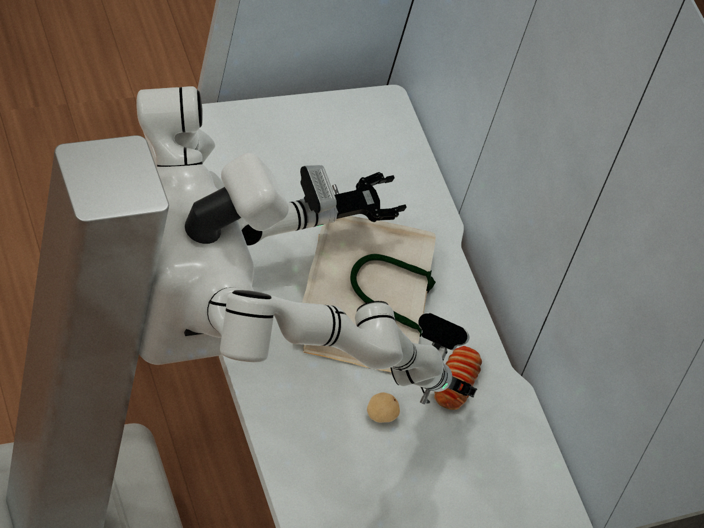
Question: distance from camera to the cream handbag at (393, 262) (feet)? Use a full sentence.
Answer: The cream handbag at (393, 262) is at a depth of 14.8 ft.

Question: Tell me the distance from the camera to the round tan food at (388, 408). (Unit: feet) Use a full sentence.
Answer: The round tan food at (388, 408) has a depth from the camera of 14.1 ft.

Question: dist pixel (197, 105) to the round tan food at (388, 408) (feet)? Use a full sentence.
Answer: distance from pixel (197, 105) to the round tan food at (388, 408) is roughly 2.4 ft

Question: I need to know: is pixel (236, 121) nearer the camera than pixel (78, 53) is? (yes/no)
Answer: Yes.

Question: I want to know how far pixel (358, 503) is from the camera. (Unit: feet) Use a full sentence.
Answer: The z-distance from the camera to pixel (358, 503) is 13.8 ft.

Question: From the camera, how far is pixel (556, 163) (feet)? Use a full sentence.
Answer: The depth at pixel (556, 163) is 13.9 ft.

